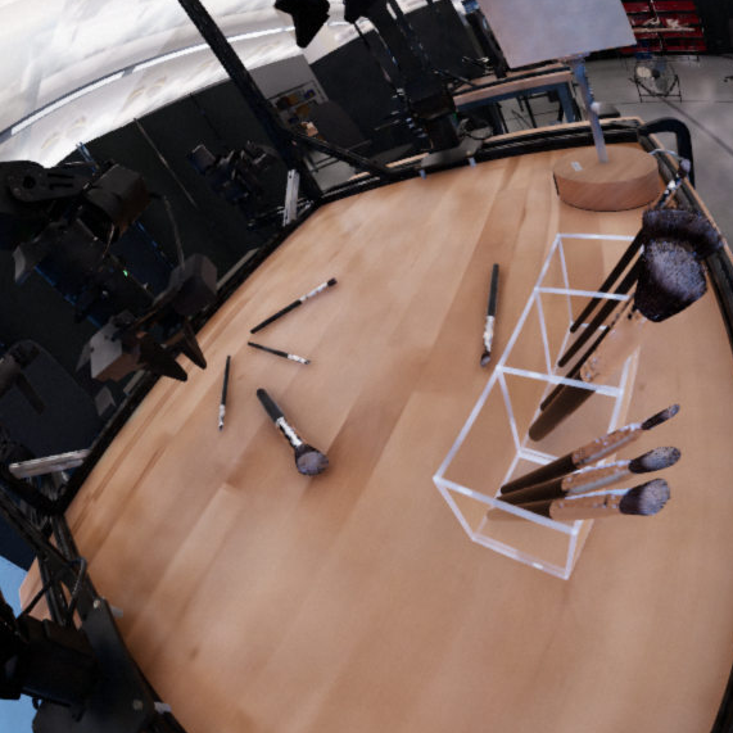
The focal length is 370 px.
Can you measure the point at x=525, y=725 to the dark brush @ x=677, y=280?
0.189 meters
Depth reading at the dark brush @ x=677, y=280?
0.078 meters
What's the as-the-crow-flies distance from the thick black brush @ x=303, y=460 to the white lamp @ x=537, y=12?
0.443 meters
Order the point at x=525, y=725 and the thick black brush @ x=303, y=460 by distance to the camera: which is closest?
The point at x=525, y=725
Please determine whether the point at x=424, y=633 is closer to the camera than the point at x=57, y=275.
Yep
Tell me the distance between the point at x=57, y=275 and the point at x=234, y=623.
0.297 meters
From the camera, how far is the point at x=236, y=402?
0.388 meters
